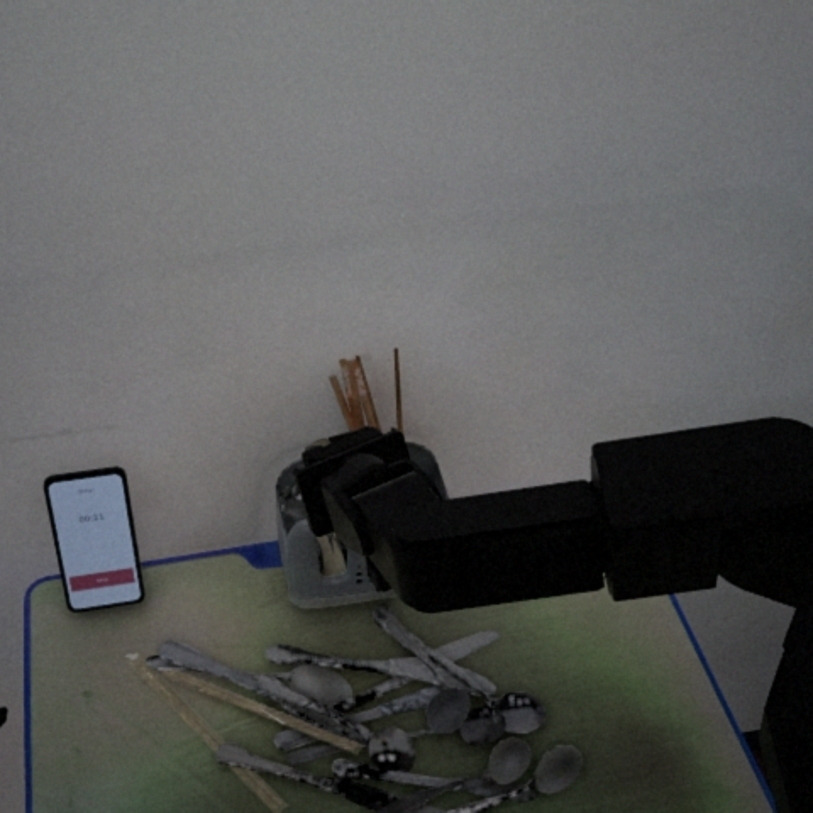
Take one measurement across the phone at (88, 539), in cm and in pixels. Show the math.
Actual size ≈ 8.0 cm
Edges: (54, 545), (135, 532)
Size in the image = √((135 − 54)² + (545 − 532)²) = 82 px
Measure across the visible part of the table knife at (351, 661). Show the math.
Actual size ≈ 16.5 cm
Edges: (266, 651), (431, 671)
Size in the image = √((431 − 266)² + (671 − 651)²) = 166 px
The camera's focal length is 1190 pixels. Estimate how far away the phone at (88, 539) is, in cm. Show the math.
Depth = focal length × actual size / size in the image = 1190 × 8.0 / 82 = 116.1 cm
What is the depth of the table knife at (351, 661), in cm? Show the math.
Depth = focal length × actual size / size in the image = 1190 × 16.5 / 166 = 118.3 cm
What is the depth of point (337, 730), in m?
1.120
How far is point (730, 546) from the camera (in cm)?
86.7
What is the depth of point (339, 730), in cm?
112.0
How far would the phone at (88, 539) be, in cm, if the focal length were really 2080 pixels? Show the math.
Depth = focal length × actual size / size in the image = 2080 × 8.0 / 82 = 202.9 cm
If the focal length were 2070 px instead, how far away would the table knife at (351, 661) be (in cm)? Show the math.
Depth = focal length × actual size / size in the image = 2070 × 16.5 / 166 = 205.8 cm
